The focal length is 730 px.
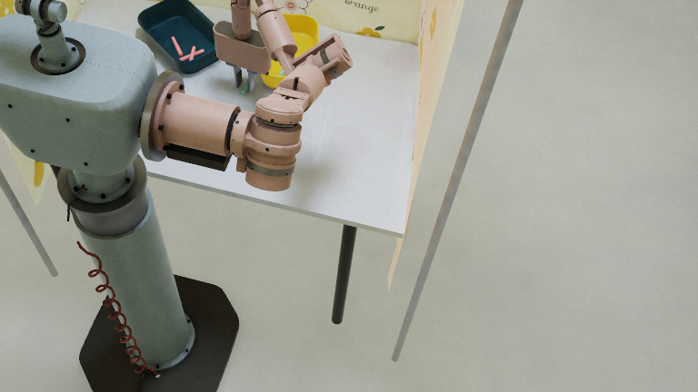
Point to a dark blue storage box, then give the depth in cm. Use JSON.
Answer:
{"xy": [152, 24], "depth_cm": 206.1}

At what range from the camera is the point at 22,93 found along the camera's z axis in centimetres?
120.4

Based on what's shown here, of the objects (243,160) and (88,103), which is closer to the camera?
(88,103)

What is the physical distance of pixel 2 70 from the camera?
122.0cm

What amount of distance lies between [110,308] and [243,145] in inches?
50.60

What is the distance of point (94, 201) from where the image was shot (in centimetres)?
150.7

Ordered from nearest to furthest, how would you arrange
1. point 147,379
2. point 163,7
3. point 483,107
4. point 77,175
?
1. point 483,107
2. point 77,175
3. point 163,7
4. point 147,379

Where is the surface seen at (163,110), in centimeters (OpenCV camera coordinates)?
(-32.4, -15.0, 126.3)

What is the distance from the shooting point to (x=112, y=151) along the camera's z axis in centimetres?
129.6

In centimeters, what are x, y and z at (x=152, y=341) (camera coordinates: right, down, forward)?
(-56.5, 41.9, 208.1)

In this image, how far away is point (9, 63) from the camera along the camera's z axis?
123.0 cm

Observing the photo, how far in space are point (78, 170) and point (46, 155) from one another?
6.1 cm

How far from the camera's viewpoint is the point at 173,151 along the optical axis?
52.40 inches

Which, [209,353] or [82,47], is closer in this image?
[82,47]

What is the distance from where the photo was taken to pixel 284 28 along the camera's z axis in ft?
5.343

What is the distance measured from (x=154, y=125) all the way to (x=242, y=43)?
0.590 metres

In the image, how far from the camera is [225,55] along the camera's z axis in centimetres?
184.8

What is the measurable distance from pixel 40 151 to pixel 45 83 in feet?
0.577
